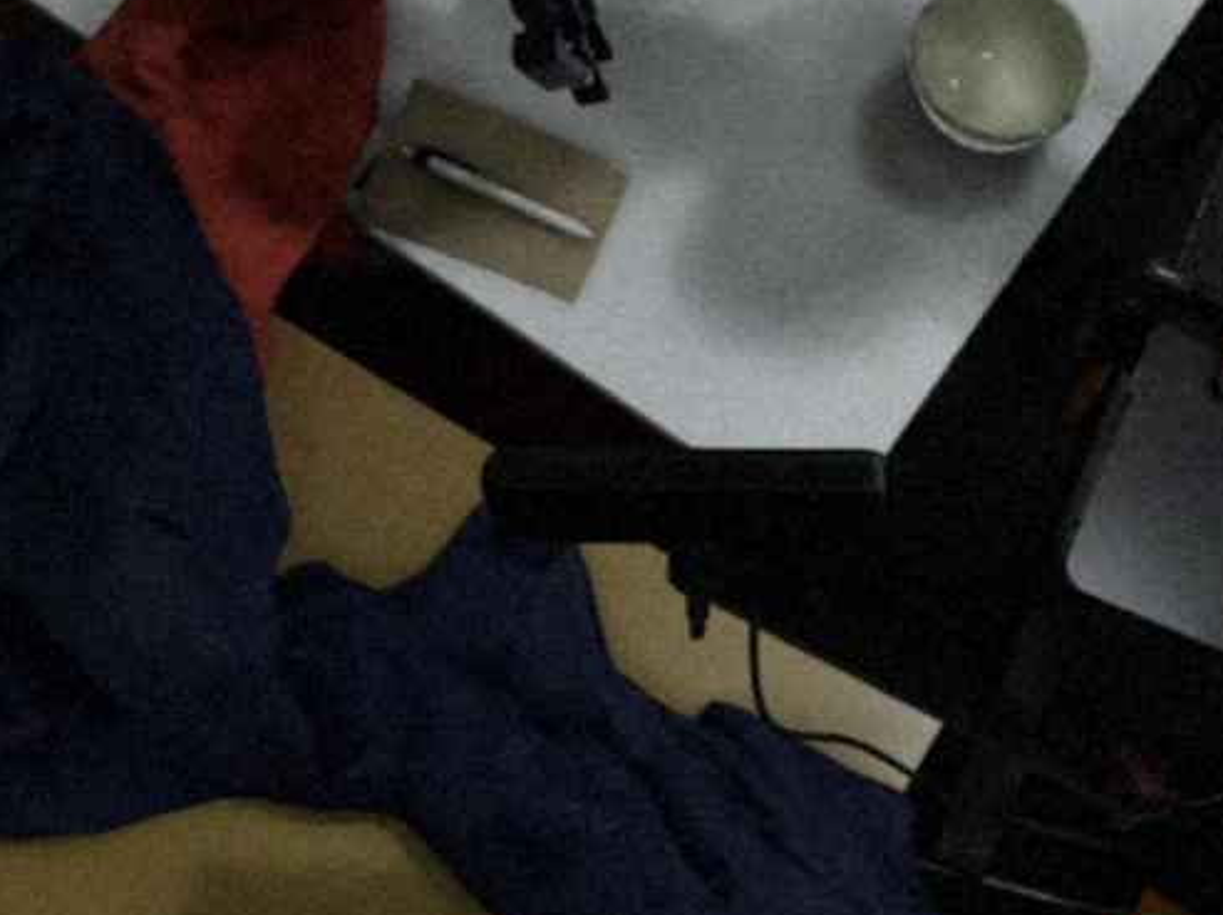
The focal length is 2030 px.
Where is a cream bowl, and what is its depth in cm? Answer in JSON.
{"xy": [1025, 58], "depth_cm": 147.0}
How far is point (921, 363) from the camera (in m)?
1.41
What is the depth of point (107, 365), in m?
1.28
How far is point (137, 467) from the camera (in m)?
1.25
